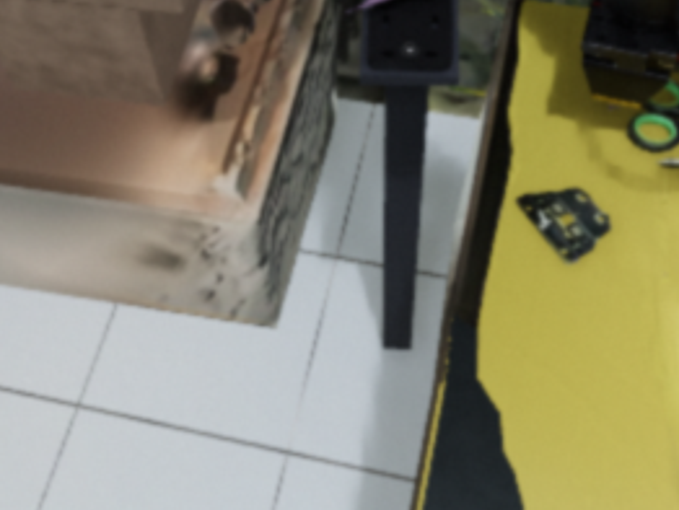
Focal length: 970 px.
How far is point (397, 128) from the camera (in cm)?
98.1
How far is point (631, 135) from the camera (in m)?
0.742
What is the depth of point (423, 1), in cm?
81.3
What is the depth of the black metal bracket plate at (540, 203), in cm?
71.8
